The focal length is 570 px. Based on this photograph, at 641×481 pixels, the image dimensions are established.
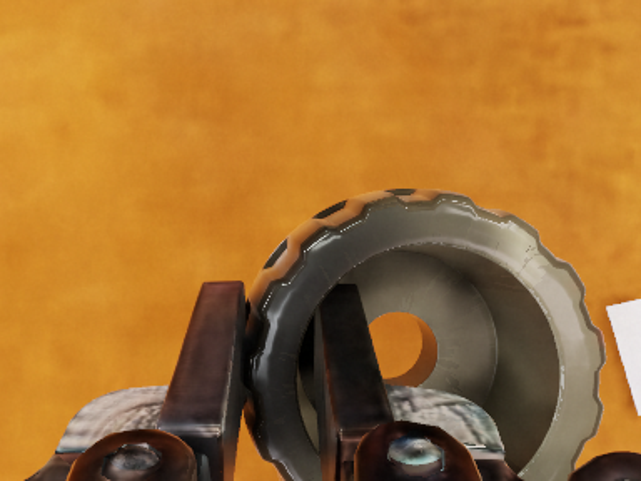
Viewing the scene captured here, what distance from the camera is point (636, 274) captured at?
7.85 inches

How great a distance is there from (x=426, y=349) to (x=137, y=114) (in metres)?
0.141

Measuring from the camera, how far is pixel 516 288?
0.095m

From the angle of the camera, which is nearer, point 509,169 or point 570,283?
point 570,283

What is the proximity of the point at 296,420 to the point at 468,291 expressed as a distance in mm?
43

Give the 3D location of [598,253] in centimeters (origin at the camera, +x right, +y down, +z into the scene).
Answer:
(9.3, 0.4, 20.0)

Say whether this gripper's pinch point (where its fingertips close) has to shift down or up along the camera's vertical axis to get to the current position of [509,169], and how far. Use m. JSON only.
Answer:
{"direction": "up", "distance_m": 0.042}

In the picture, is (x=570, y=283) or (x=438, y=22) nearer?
(x=570, y=283)

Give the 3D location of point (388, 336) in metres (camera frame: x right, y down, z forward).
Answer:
(0.023, 0.033, 0.198)

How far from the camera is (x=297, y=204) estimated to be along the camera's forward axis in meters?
0.200

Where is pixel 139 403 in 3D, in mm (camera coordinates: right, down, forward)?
(-22, 20, 69)

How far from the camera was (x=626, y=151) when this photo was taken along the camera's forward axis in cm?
20.2

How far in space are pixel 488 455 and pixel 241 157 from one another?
0.153 metres

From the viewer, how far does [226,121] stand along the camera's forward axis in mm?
203

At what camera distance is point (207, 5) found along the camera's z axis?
0.207 metres

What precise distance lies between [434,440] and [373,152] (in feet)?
0.501

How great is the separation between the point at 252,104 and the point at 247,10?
0.116ft

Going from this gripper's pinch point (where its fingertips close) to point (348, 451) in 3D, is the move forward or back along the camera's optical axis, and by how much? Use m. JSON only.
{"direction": "back", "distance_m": 0.036}

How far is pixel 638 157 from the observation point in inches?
7.96

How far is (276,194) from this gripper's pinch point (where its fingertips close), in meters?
0.107

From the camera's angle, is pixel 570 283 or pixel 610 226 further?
pixel 610 226

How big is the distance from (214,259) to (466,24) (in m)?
0.122

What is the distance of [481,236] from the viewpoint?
90 millimetres

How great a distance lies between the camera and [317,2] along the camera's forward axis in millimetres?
207

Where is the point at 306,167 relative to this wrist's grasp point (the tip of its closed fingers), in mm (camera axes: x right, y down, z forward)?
(3, -43, 102)
